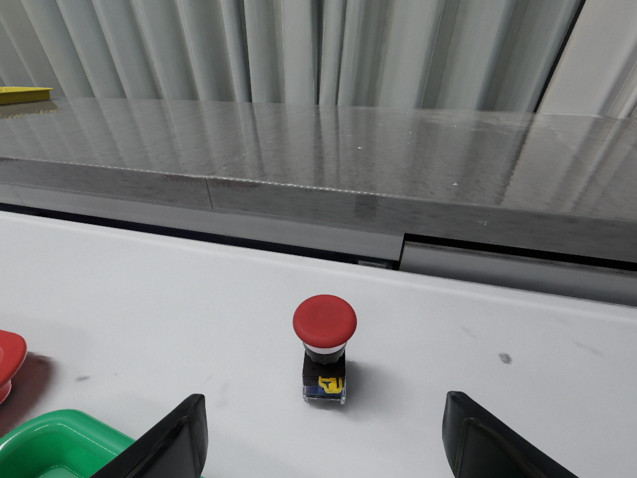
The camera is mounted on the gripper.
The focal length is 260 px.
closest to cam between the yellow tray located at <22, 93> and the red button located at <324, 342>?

The red button

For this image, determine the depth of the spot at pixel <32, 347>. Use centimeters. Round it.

Around 23 cm

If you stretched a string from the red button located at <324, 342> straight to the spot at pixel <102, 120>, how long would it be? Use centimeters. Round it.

Around 70 cm

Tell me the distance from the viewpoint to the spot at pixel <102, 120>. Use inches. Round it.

Around 22 in

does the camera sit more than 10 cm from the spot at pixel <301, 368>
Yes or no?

Yes

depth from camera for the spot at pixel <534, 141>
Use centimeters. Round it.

Around 41 cm

